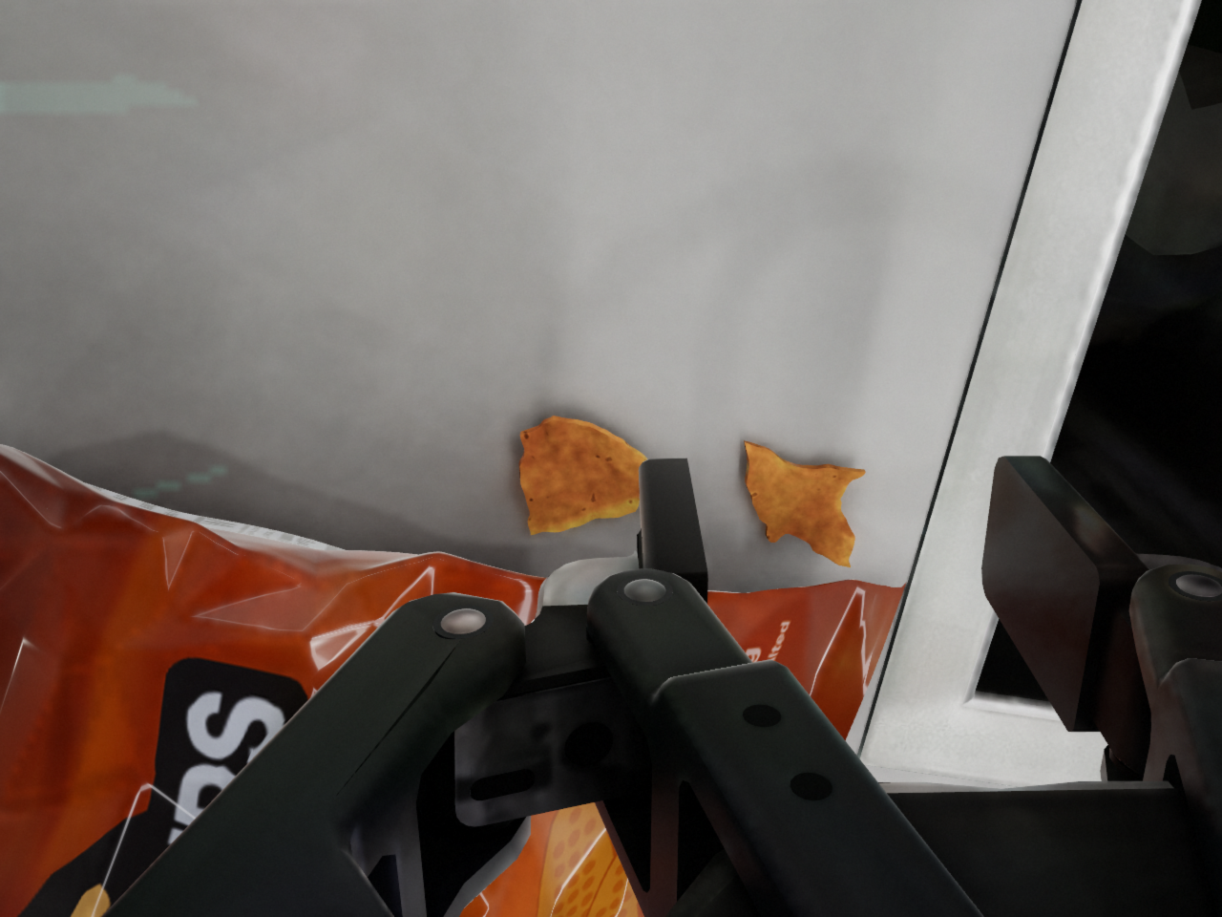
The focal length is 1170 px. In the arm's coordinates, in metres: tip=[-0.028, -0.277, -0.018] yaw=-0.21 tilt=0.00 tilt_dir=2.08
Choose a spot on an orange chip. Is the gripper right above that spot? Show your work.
Orange chip: pixel (801, 514)
Where the gripper would land: (797, 430)
Offset right in the picture ≈ 0.001 m
Offset up in the picture ≈ -0.014 m
Picture right, in the arm's axes = (cos(yaw), sin(yaw)) = (cos(-0.21), sin(-0.21)) = (0.978, -0.208)
Picture up, in the arm's axes = (-sin(yaw), cos(yaw)) = (0.208, 0.978)
Move = offset right * picture right + offset up * picture up = 0.001 * (0.978, -0.208) + (-0.014) * (0.208, 0.978) = (-0.002, -0.014) m
New position = tip + move = (-0.028, -0.277) + (-0.002, -0.014) = (-0.030, -0.291) m
Length of the move = sqrt((-0.002)^2 + (-0.014)^2) = 0.014 m
Lined up (within 0.02 m)? 0.014 < 0.02, so yes
